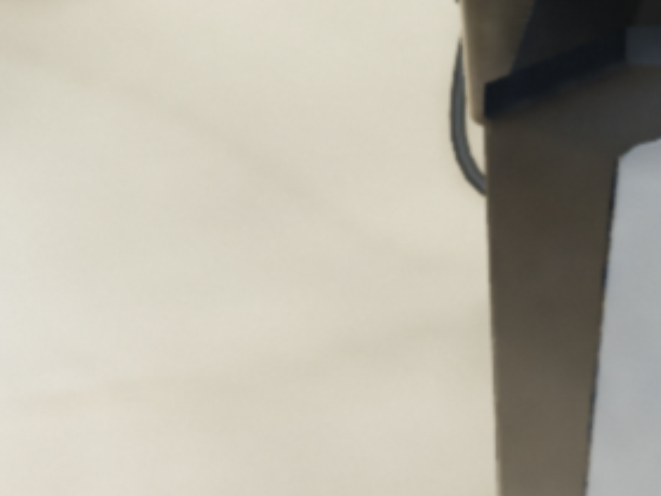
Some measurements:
**Question:** How long would a straight line from the surface at x=107, y=275 to the surface at x=17, y=260 be?
**Answer:** about 15 mm

**Question:** Compared with the surface at x=225, y=10, is the surface at x=626, y=348 farther from the camera? True or false?
**Answer:** false

**Question:** What depth does the camera see the surface at x=357, y=471 at?
**Answer:** about 279 mm

**Question:** Does the surface at x=17, y=260 fall at a range of less than 600 mm from the camera? True or false?
**Answer:** true

**Question:** I'm checking: the surface at x=107, y=275 further than 200 mm from the camera? True or false?
**Answer:** true

**Question:** Estimate the camera's range to the surface at x=8, y=303.
**Answer:** about 294 mm

**Question:** Estimate the distance between the camera and the surface at x=381, y=218.
**Answer:** about 293 mm

